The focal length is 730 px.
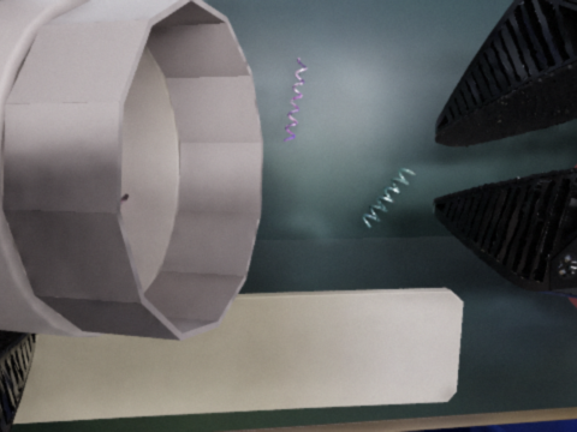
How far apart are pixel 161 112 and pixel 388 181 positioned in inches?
3.89

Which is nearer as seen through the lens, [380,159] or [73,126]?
[73,126]

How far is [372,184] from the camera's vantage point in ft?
0.85

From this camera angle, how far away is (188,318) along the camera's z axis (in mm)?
167

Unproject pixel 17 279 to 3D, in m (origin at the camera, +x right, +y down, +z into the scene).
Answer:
(-0.051, 0.012, 0.135)

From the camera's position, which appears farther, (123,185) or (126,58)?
(123,185)

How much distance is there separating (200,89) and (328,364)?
0.381 ft

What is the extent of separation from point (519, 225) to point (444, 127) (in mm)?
45

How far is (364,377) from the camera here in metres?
0.26

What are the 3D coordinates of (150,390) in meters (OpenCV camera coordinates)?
(-0.046, 0.059, 0.244)

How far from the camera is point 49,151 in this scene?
0.416 feet

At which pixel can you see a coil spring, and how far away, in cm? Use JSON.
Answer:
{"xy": [403, 180], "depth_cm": 25.6}

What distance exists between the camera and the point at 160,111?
0.19m

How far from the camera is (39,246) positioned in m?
0.13

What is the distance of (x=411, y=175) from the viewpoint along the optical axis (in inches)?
10.35

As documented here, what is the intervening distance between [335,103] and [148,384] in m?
0.12

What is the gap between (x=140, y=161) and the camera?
0.656 feet
